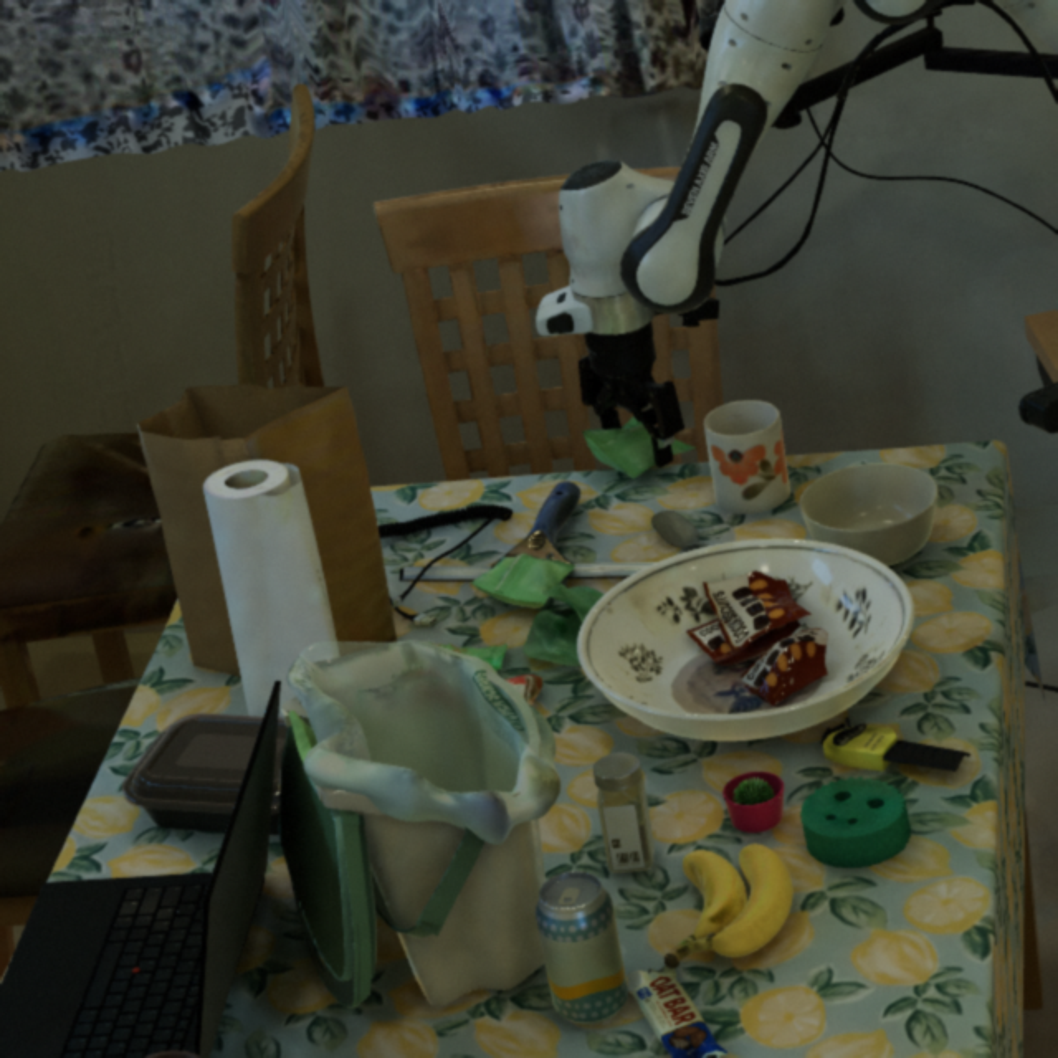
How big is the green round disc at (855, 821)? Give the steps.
Real size ≈ 9.4 cm
Edge pixels: (803, 831), (907, 813)
Size in pixels = √((907 − 803)² + (831 − 813)²) = 106 px
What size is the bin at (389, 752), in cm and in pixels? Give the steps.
Real size ≈ 31.6 cm
Edge pixels: (419, 641), (419, 986)
Size in pixels = 986 − 641 = 345 px
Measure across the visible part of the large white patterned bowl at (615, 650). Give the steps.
Real size ≈ 32.8 cm
Edge pixels: (577, 639), (907, 639)
Size in pixels = 907 − 577 = 330 px
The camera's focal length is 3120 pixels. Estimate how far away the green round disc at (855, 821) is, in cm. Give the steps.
Depth = focal length × real size / size in pixels = 3120 × 9.4 / 106 = 276.7 cm
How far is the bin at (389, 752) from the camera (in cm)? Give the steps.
Depth = focal length × real size / size in pixels = 3120 × 31.6 / 345 = 285.8 cm
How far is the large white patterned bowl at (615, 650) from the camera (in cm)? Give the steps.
Depth = focal length × real size / size in pixels = 3120 × 32.8 / 330 = 310.1 cm
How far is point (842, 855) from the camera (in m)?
2.785
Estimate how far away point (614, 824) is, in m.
2.814
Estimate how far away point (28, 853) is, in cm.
355.9
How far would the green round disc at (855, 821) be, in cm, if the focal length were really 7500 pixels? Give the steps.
Depth = focal length × real size / size in pixels = 7500 × 9.4 / 106 = 665.1 cm
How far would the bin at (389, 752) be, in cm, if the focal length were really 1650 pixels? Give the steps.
Depth = focal length × real size / size in pixels = 1650 × 31.6 / 345 = 151.1 cm
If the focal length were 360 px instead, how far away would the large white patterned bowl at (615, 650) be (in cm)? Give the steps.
Depth = focal length × real size / size in pixels = 360 × 32.8 / 330 = 35.8 cm
